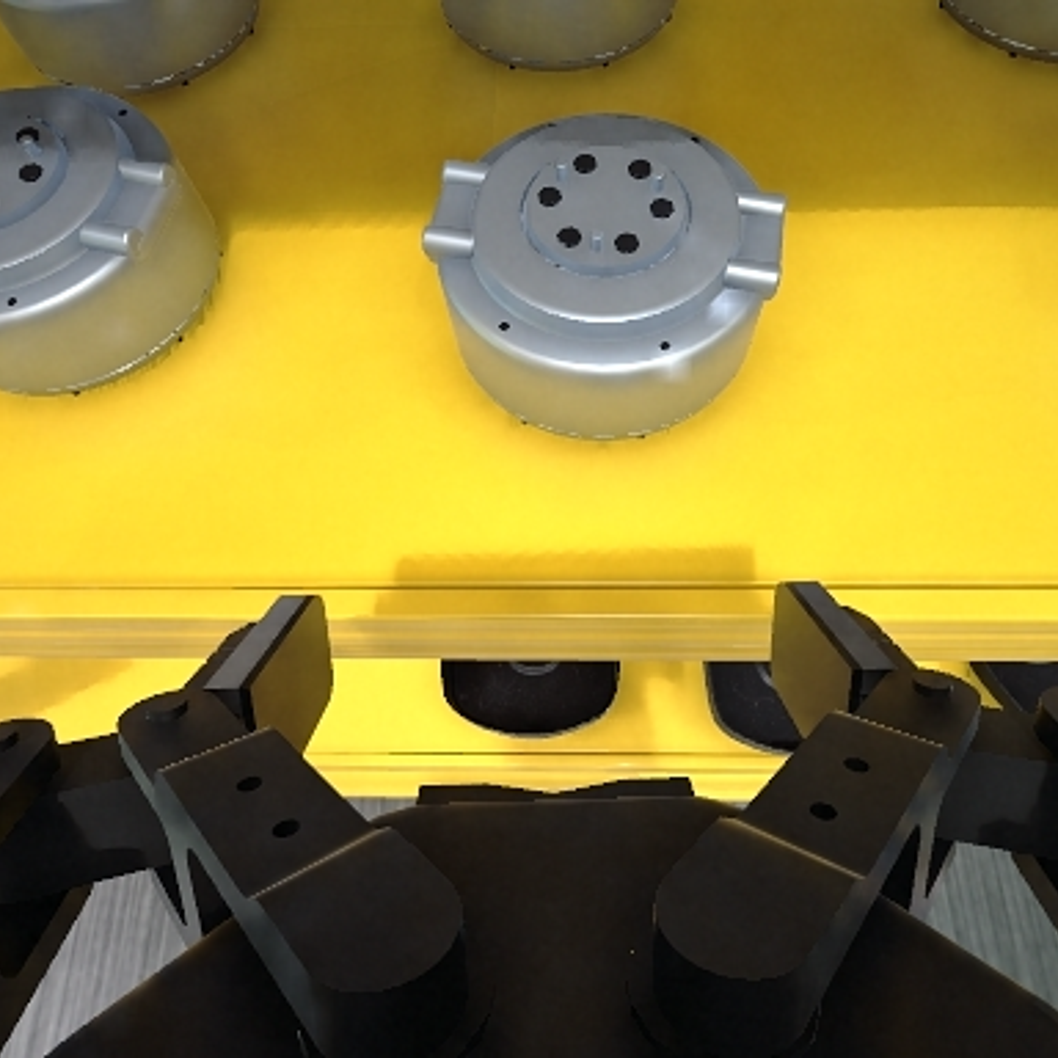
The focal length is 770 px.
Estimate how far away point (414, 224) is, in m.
0.263
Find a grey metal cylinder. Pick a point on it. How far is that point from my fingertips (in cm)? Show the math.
Where the fingertips would meet: pixel (551, 620), depth ≈ 15.3 cm
Grey metal cylinder: pixel (560, 232), depth ≈ 19.8 cm
Ahead = object depth − fingertip depth = 19.8 − 15.3 = 4.5 cm
Right of the fingertips ≈ 0.2 cm
Down from the fingertips ≈ -9.5 cm
Distance = √(ahead² + right² + down²) = √(4.5² + 0.2² + (-9.5)²) = 10.5 cm
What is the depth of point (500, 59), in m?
0.288
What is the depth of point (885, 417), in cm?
22.9
